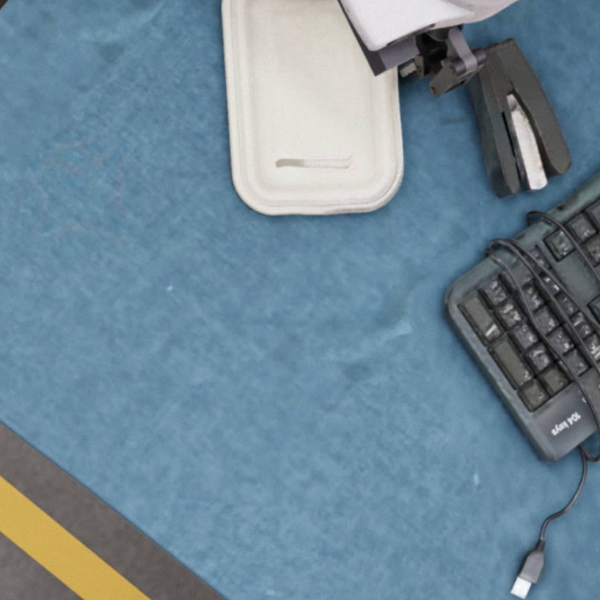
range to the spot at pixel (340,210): 1.32 m
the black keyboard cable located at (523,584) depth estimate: 1.33 m
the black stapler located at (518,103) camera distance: 1.34 m
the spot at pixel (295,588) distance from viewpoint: 1.30 m
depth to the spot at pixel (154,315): 1.29 m
